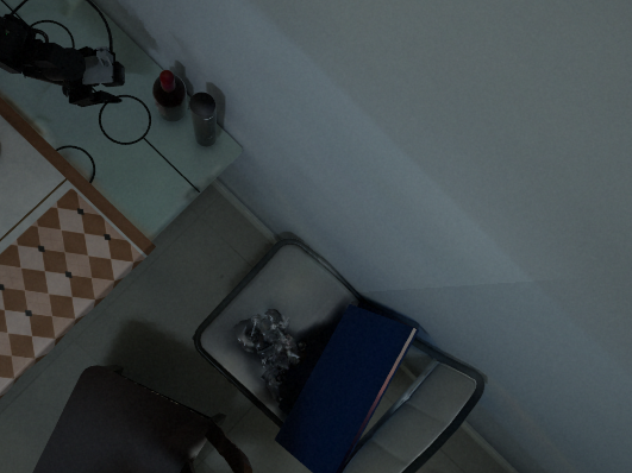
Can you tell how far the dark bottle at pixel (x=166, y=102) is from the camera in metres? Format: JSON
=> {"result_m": 1.37}
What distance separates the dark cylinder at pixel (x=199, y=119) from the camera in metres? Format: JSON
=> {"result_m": 1.27}
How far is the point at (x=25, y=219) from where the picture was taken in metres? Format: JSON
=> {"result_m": 1.41}
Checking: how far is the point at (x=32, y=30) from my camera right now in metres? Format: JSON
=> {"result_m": 1.12}
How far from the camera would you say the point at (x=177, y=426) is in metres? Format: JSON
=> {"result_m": 1.74}
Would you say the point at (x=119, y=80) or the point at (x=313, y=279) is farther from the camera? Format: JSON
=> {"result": "point at (x=313, y=279)"}
